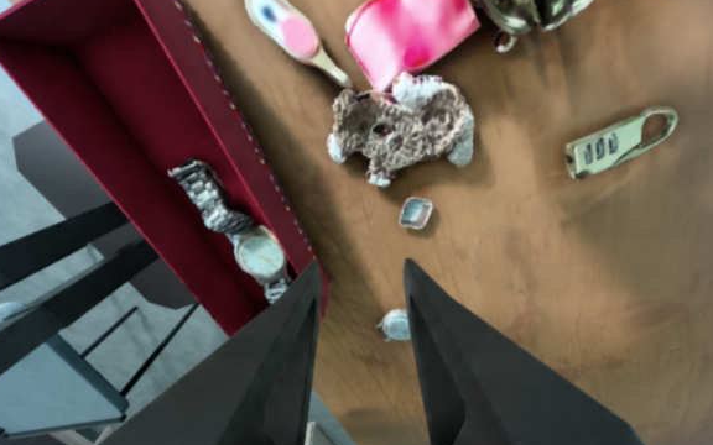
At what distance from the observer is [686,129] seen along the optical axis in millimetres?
130

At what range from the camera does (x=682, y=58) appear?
0.12m

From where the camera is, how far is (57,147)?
637mm

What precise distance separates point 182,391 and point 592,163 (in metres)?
0.19

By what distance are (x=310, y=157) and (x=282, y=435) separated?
12.2 centimetres

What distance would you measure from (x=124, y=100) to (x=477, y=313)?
26.1 cm

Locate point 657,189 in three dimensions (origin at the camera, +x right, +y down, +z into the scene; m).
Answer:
(0.183, -0.020, 0.146)

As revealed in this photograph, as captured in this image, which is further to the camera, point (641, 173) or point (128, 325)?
point (128, 325)

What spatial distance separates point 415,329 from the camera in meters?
0.09

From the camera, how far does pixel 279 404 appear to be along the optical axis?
84mm

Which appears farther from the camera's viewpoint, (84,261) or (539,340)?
(84,261)

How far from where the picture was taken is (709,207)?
149mm

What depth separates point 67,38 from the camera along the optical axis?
115 mm

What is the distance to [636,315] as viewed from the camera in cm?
19.0

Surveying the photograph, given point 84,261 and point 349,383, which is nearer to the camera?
point 349,383

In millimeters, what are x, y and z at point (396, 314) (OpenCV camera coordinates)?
(31, 68, 187)

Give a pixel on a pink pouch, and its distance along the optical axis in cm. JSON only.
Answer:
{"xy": [426, 10], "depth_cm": 10.3}

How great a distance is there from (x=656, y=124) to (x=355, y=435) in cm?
35.6

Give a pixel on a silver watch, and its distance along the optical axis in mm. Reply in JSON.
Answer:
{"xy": [263, 251], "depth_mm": 161}
